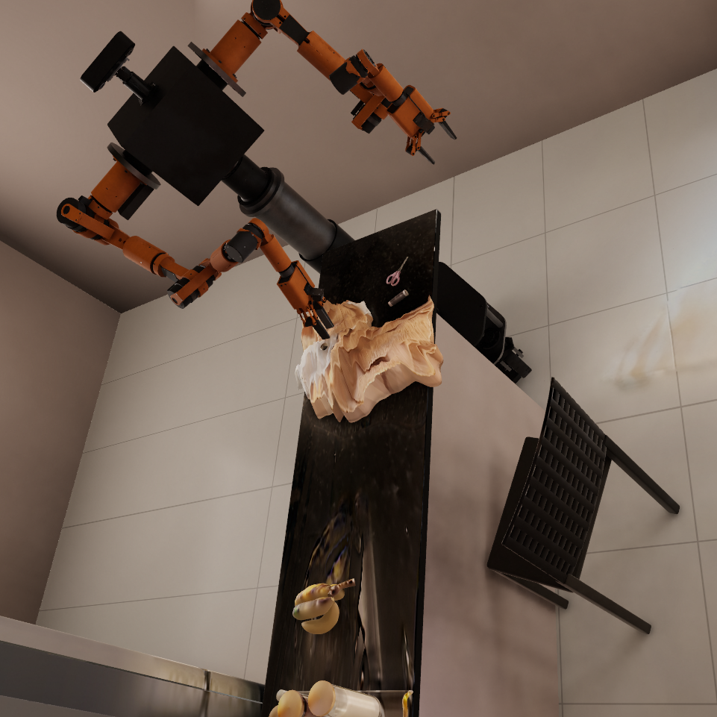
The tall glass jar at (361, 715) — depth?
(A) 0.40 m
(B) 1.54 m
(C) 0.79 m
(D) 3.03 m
B

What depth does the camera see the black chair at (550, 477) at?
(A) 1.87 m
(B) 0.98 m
A

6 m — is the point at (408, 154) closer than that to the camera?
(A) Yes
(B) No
A

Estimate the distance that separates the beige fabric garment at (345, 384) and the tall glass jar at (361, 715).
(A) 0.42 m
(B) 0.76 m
B

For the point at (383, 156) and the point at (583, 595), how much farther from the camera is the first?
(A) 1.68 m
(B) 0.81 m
A

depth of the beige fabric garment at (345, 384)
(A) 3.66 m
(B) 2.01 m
B

